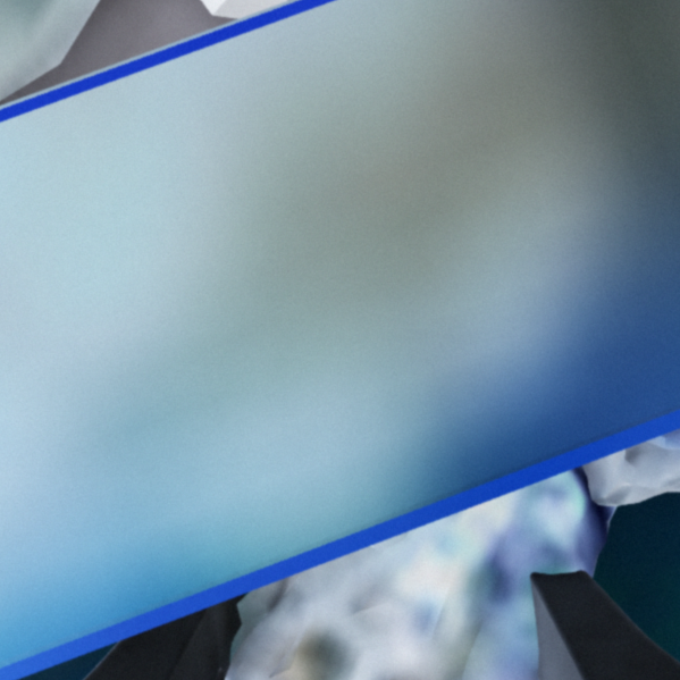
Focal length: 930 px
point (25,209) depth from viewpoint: 4.3 cm.
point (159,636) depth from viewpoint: 8.8 cm.
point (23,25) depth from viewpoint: 6.8 cm.
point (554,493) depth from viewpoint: 9.3 cm.
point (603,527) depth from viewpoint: 9.6 cm.
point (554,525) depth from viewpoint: 9.2 cm.
